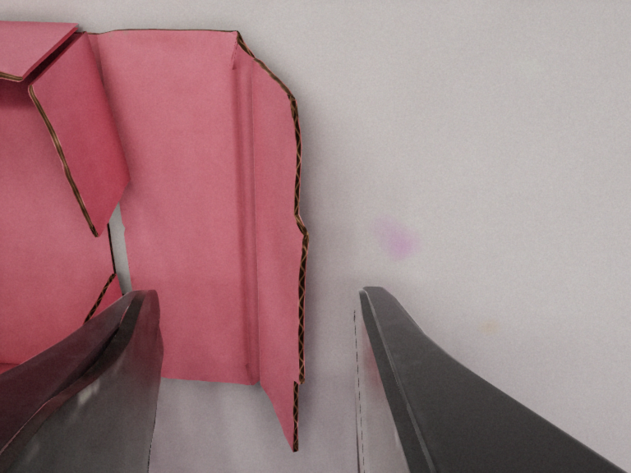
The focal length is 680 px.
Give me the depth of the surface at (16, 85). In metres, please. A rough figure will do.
I'd say 0.12 m.

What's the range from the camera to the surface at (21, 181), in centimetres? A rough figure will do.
Approximately 13 cm.

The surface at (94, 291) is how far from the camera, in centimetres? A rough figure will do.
Around 14 cm.

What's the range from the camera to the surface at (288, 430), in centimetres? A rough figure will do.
Approximately 13 cm.

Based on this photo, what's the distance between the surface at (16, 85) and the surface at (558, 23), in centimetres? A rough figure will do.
It comes to 9 cm.

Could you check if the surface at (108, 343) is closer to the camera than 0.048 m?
Nope

